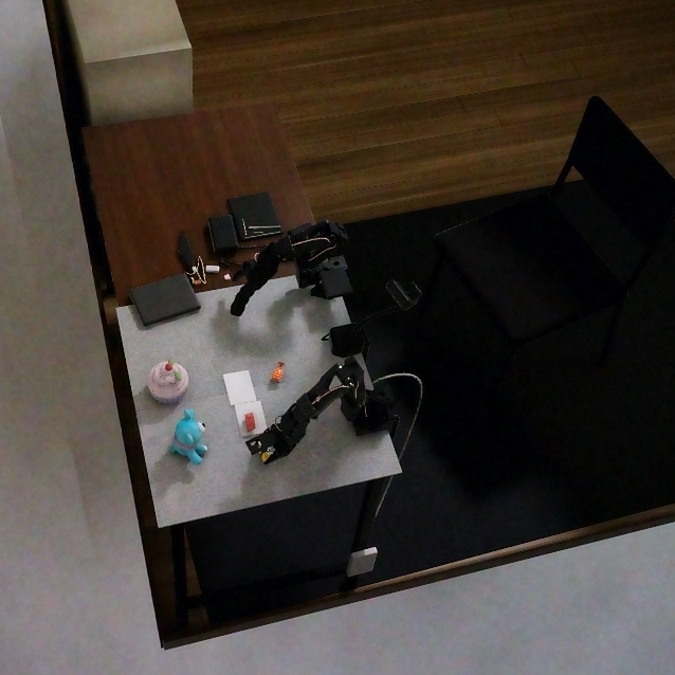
Prompt: Distance of the white card near x=240, y=409 relative to the power supply near x=224, y=223?
Response: My estimate is 55 centimeters.

Prompt: Range to the spot at x=315, y=456?
Response: Depth: 266 centimeters.

Prompt: Nearer to camera: the spot at x=183, y=31, or the white card near x=240, y=409?
Response: Closer: the white card near x=240, y=409

Prompt: Is the cupcake toy near x=172, y=383 at a shallower depth than the spot at x=588, y=452? Yes or no?
Response: yes

Prompt: Tell me how far into the scene the chair near x=530, y=236 sits, measured from the camera.
Response: The camera is 342 centimeters from the chair near x=530, y=236.

Prompt: The spot at x=268, y=290 is how far from the camera?
Response: It's 291 centimeters away.

